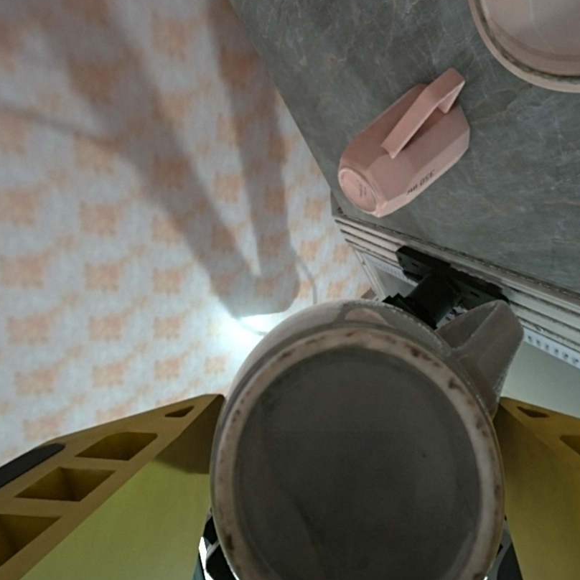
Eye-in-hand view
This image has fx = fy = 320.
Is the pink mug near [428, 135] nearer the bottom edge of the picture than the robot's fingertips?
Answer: No.
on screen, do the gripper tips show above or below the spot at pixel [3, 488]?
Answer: Above.
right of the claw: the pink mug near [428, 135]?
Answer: Yes.
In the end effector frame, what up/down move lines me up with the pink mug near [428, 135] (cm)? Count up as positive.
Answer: +7.3
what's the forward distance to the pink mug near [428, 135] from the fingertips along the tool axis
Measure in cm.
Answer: 22.5
